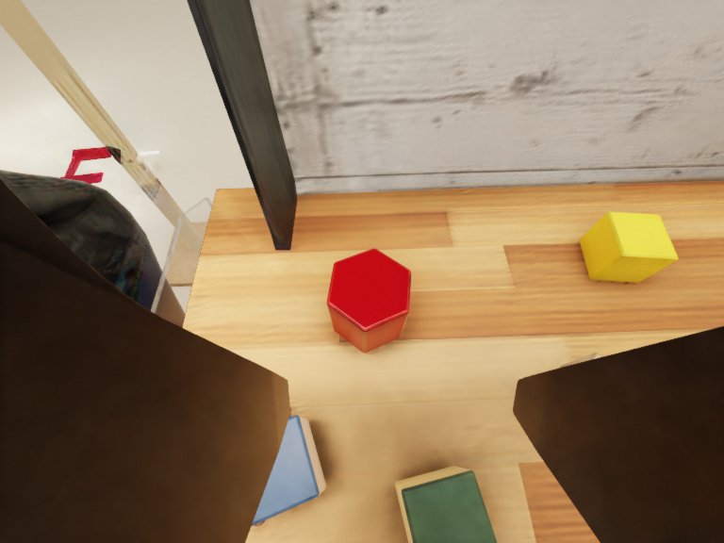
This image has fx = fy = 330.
Need to know the nearer one: the yellow box at (615, 255) or the red block at (355, 304).
The red block
Measure how far the yellow box at (615, 255) and the red block at (355, 304) are from each other.
0.144m
Camera distance of the spot at pixel (258, 209)?
0.222m
Distance, the spot at pixel (582, 459) to the spot at pixel (518, 486)?
0.102m
